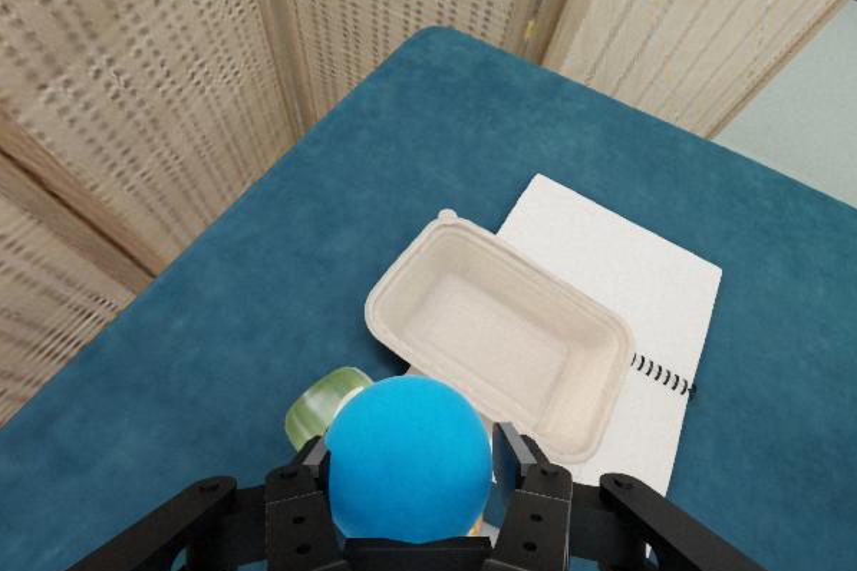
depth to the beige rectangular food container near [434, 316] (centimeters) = 31
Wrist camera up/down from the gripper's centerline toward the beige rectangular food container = up
